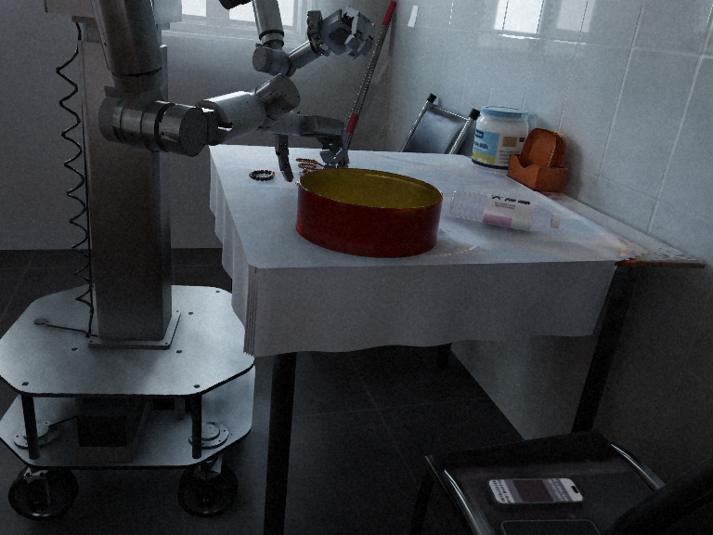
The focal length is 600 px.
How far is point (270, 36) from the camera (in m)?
1.64
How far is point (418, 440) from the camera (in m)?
1.78
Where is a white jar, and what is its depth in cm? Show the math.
Position in the image: (494, 134)
Opposite edges: (496, 173), (503, 119)
Size in pixels = sqrt((503 - 496)^2 + (173 - 119)^2) = 54 px
Physical size ≈ 15.3 cm
Distance from the camera = focal length * physical size / size in pixels = 600 * 15.3 / 54 = 170.0 cm
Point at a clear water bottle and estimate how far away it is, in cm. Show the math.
Position in the image: (485, 211)
Opposite edges: (450, 201), (552, 220)
Size in pixels = sqrt((552 - 450)^2 + (220 - 201)^2) = 104 px
Physical size ≈ 21.2 cm
Distance from the camera = focal length * physical size / size in pixels = 600 * 21.2 / 104 = 122.3 cm
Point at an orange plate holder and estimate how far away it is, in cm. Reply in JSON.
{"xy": [539, 181], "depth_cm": 159.1}
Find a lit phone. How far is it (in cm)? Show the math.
Position in the image: (540, 498)
Opposite edges: (489, 493), (580, 492)
Size in pixels = sqrt((580 - 489)^2 + (493 - 492)^2) = 91 px
Physical size ≈ 15.8 cm
Distance from the camera = focal length * physical size / size in pixels = 600 * 15.8 / 91 = 104.2 cm
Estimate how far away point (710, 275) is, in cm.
119.9
